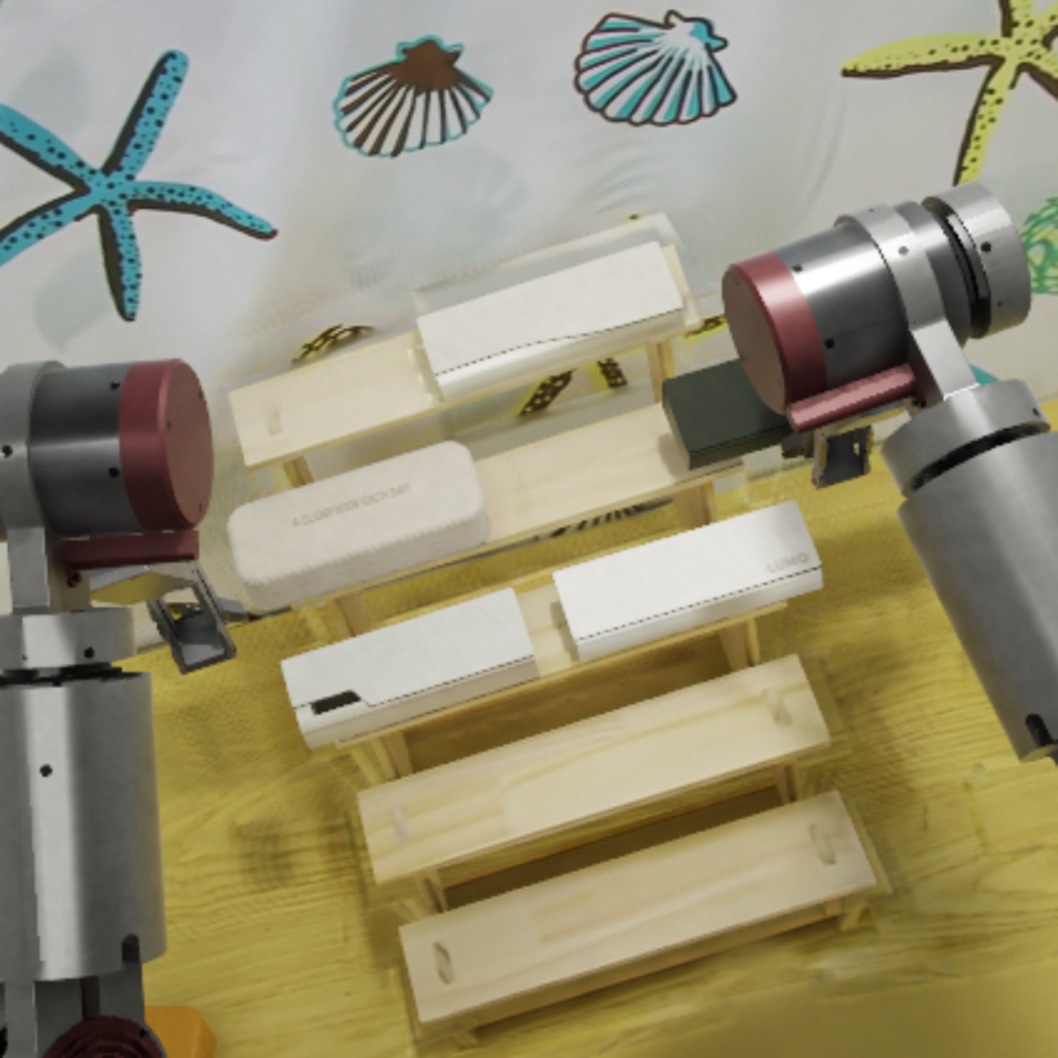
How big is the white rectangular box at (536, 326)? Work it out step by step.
Real size ~ 15.9 cm
Endpoints: (430, 361), (674, 282)
Size in pixels = sqrt((674 - 430)**2 + (361 - 282)**2) = 256 px
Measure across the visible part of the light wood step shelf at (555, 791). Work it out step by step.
Real size ~ 30.0 cm
Endpoints: (368, 849), (818, 711)
Size in pixels = sqrt((818 - 368)**2 + (849 - 711)**2) = 471 px
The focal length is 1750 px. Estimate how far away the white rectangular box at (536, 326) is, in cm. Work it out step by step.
Depth = focal length * real size / size in pixels = 1750 * 15.9 / 256 = 108.7 cm
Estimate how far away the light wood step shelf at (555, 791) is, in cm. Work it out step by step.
Depth = focal length * real size / size in pixels = 1750 * 30.0 / 471 = 111.5 cm
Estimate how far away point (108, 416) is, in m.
0.641
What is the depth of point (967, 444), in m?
0.667
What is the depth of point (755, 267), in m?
0.703
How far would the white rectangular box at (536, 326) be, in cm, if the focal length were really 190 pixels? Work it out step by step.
Depth = focal length * real size / size in pixels = 190 * 15.9 / 256 = 11.8 cm
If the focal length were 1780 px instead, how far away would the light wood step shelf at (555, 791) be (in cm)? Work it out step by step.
Depth = focal length * real size / size in pixels = 1780 * 30.0 / 471 = 113.4 cm
